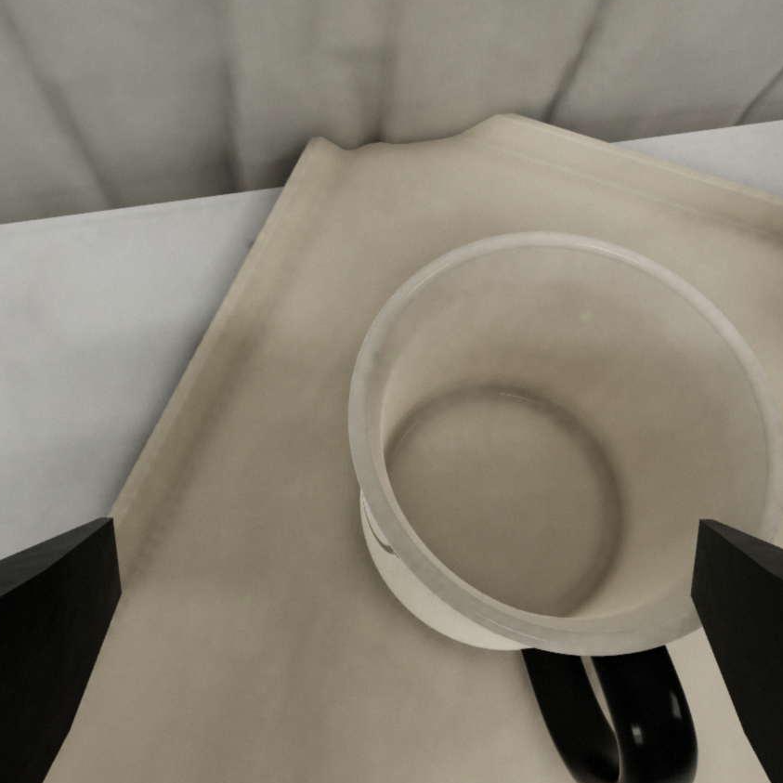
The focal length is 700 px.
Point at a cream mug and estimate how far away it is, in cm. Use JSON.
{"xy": [514, 380], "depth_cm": 19.6}
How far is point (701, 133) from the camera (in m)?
0.262
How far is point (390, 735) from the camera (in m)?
0.166
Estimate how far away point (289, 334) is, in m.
0.210
